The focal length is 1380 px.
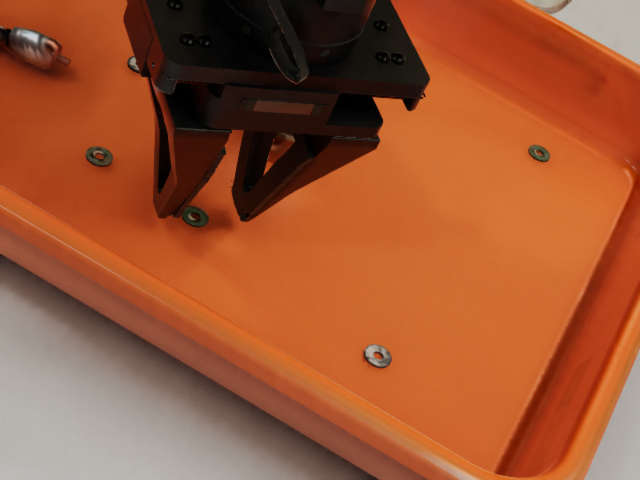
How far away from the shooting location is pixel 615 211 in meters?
0.666

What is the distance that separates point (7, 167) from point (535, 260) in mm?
235

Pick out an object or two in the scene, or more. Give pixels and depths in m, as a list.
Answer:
- dark washer (109,160): 0.572 m
- reel handle (23,48): 0.592 m
- green washer (194,222): 0.563 m

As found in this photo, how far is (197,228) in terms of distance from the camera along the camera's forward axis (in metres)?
0.563

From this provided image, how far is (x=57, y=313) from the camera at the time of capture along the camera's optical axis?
0.512 meters

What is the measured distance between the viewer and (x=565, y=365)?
570 millimetres

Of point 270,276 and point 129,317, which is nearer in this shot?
point 129,317

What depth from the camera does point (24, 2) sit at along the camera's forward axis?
2.067 feet

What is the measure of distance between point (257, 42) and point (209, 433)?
0.140 meters

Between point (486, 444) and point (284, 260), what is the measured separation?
0.111 meters

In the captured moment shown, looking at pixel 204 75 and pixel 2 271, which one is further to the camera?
pixel 2 271

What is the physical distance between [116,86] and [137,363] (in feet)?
0.505

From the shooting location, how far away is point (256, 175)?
0.559 metres

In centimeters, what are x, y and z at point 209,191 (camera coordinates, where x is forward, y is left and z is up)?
(58.1, 4.6, 2.0)

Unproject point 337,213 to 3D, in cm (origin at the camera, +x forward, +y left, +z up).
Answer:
(59.8, -0.8, 1.1)

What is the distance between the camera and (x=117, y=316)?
0.507 m

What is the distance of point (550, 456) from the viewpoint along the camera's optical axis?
493 millimetres

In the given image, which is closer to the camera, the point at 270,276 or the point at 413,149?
the point at 270,276
